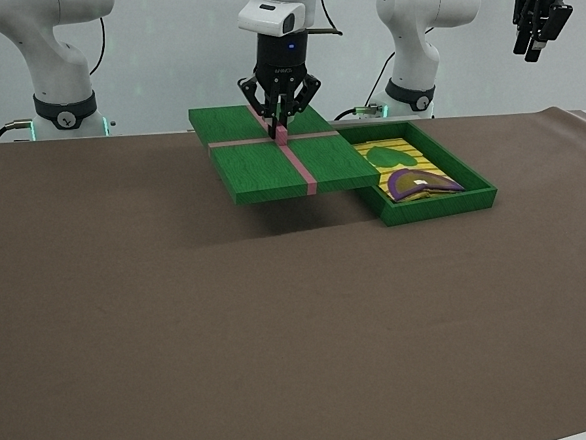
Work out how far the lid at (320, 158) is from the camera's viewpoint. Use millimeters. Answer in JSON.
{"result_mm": 826}
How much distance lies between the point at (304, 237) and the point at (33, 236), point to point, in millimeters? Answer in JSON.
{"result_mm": 398}
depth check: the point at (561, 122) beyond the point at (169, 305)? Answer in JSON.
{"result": true}
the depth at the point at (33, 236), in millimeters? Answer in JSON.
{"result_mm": 777}
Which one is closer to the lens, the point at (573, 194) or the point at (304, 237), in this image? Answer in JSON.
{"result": "point at (304, 237)"}
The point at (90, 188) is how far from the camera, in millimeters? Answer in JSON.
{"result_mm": 892}
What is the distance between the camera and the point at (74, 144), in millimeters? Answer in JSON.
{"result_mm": 1015}
